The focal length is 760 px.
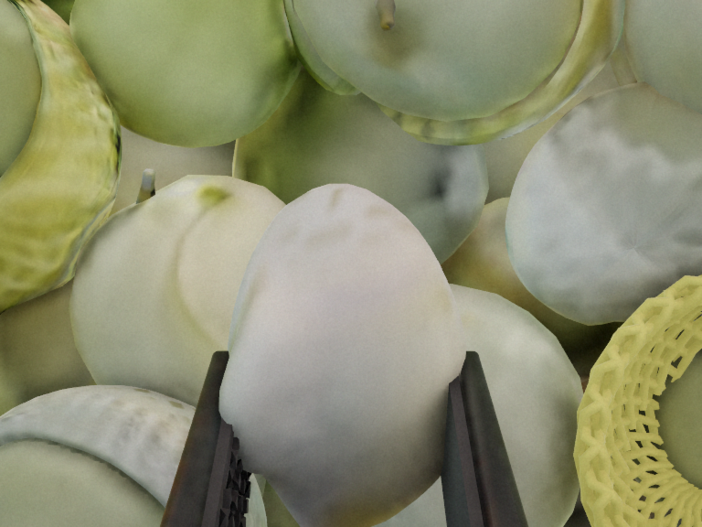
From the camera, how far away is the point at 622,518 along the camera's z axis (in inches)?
7.71

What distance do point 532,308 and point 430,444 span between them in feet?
0.496

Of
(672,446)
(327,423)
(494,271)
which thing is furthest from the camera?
(494,271)

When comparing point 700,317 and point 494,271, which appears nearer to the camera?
point 700,317

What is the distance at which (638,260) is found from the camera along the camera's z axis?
8.74 inches

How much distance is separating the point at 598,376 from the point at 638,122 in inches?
2.91

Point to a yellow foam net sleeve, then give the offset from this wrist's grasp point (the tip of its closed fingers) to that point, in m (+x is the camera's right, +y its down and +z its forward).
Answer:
[594, 457], offset (0.069, 0.026, 0.058)

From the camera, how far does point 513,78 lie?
0.717ft

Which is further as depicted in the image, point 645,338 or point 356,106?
point 356,106

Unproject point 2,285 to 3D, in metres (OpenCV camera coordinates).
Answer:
(-0.105, 0.007, 0.229)

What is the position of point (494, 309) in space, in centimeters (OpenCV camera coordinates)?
(4.6, 1.5, 24.1)

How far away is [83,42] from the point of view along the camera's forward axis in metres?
0.236

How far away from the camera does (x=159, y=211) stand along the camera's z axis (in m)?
0.233

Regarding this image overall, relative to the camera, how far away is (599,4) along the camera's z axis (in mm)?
218

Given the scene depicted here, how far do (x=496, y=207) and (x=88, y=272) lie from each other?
0.519 feet

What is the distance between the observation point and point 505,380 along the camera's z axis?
21.9 cm

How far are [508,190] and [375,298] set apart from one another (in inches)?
7.35

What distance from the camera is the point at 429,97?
222 millimetres
